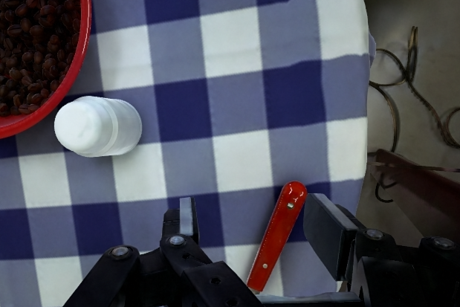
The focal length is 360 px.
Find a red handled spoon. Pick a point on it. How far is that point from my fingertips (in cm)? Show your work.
Where the fingertips would meet: pixel (248, 211), depth ≈ 17.0 cm
Red handled spoon: pixel (284, 207), depth ≈ 25.9 cm
Forward = object depth - fingertip depth = 25.9 - 17.0 = 8.9 cm
Right of the fingertips ≈ 4.2 cm
Down from the fingertips ≈ 0.6 cm
Straight-line distance = √(forward² + right² + down²) = √(8.9² + 4.2² + 0.6²) = 9.9 cm
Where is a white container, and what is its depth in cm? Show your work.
Pixel: (96, 123)
Opposite edges: (98, 97), (98, 156)
Apparent size = 156 - 97 = 59 px
Physical size ≈ 3.8 cm
Depth = focal length × physical size / apparent size = 360 × 3.8 / 59 = 23.2 cm
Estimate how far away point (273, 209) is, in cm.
27.2
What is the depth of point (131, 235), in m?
0.292
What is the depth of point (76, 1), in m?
0.255
